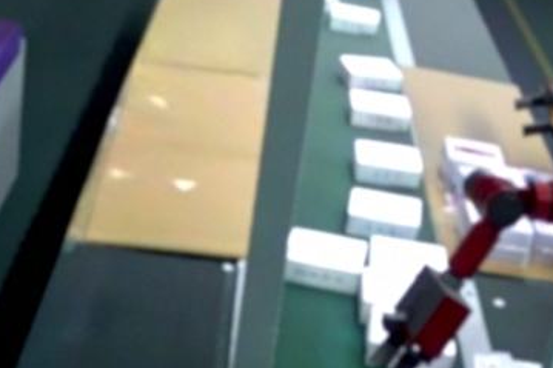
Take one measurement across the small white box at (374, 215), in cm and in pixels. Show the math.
Actual size ≈ 13.0 cm
Edge pixels: (349, 211), (418, 223)
Size in pixels = √((418 - 349)² + (223 - 211)²) = 70 px
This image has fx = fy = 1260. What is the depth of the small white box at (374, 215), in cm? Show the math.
Depth = focal length × actual size / size in pixels = 1260 × 13.0 / 70 = 234.0 cm
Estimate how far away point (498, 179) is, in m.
1.718
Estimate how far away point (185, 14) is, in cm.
338.7
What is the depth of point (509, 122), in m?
3.108
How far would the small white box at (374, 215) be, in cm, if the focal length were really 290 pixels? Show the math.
Depth = focal length × actual size / size in pixels = 290 × 13.0 / 70 = 53.9 cm
